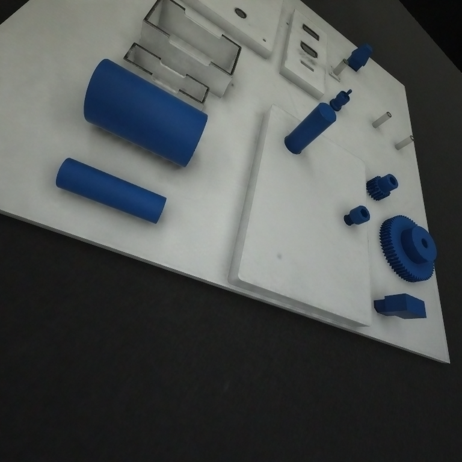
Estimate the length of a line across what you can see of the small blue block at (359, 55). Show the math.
True span ~ 2.2 cm
Opposite edges: (353, 50), (366, 62)
Span in pixels = sqrt((366 - 353)**2 + (62 - 50)**2) = 18 px
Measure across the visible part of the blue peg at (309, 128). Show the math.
True span ~ 1.6 cm
Opposite edges: (302, 120), (317, 136)
Span in pixels = sqrt((317 - 302)**2 + (136 - 120)**2) = 22 px
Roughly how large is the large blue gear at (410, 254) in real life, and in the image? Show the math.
True span ~ 6.2 cm
Opposite edges: (397, 215), (419, 281)
Span in pixels = sqrt((419 - 397)**2 + (281 - 215)**2) = 70 px
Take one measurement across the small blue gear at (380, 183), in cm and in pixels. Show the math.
True span ~ 2.2 cm
Opposite edges: (377, 176), (387, 196)
Span in pixels = sqrt((387 - 377)**2 + (196 - 176)**2) = 22 px
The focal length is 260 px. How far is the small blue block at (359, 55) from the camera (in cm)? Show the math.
Depth = focal length * true span / span in pixels = 260 * 2.2 / 18 = 31.8 cm
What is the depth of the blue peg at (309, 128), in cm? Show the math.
Depth = focal length * true span / span in pixels = 260 * 1.6 / 22 = 18.9 cm
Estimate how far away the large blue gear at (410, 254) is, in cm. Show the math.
Depth = focal length * true span / span in pixels = 260 * 6.2 / 70 = 23.0 cm
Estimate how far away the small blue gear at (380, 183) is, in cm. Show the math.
Depth = focal length * true span / span in pixels = 260 * 2.2 / 22 = 26.0 cm
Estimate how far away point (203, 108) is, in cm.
19.3
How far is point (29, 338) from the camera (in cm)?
11.2
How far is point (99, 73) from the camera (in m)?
0.12
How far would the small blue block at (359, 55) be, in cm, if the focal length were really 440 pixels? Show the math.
Depth = focal length * true span / span in pixels = 440 * 2.2 / 18 = 53.8 cm
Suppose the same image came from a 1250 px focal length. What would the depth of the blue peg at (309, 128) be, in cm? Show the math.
Depth = focal length * true span / span in pixels = 1250 * 1.6 / 22 = 90.9 cm
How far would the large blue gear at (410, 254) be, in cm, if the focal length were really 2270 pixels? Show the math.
Depth = focal length * true span / span in pixels = 2270 * 6.2 / 70 = 201.1 cm
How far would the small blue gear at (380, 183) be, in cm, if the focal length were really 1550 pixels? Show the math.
Depth = focal length * true span / span in pixels = 1550 * 2.2 / 22 = 155.0 cm
